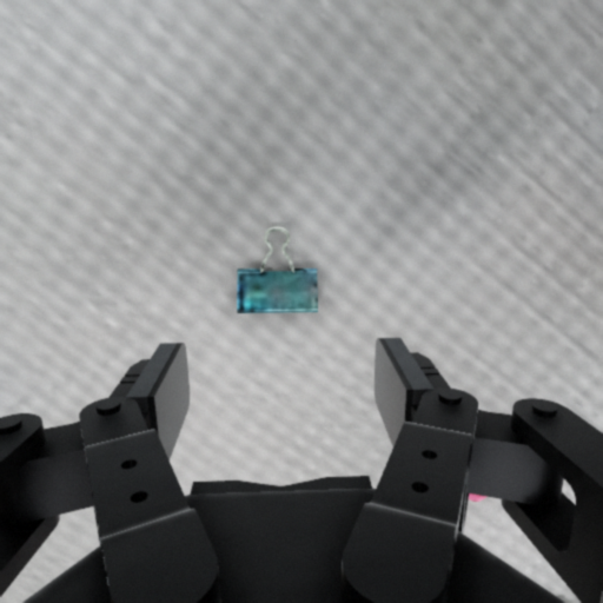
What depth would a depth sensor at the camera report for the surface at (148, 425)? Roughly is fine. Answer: 12 cm
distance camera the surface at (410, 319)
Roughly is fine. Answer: 23 cm
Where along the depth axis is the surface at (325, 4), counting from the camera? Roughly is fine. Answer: 19 cm
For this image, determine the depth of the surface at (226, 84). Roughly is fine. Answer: 19 cm
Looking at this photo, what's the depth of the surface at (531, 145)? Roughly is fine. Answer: 21 cm
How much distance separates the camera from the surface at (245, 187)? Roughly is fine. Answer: 21 cm
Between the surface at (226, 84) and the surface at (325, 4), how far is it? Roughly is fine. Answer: 5 cm
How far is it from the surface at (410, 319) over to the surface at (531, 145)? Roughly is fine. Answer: 9 cm
